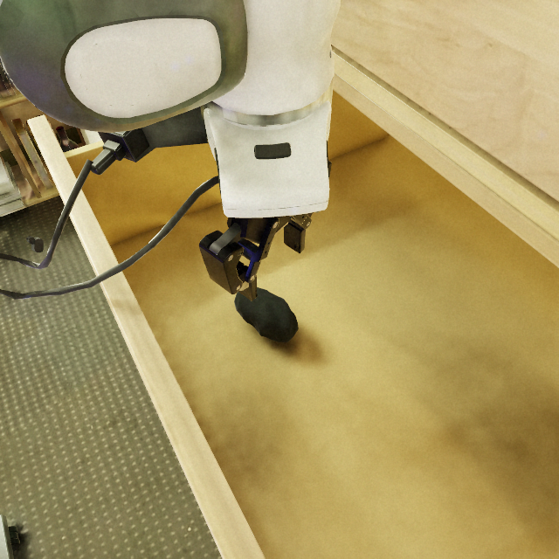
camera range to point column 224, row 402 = 20 inches.
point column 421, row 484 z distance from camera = 17 inches.
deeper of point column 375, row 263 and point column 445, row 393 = Point column 375, row 263.
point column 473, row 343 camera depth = 21 inches.
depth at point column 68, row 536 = 46 inches.
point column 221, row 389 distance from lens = 20 inches.
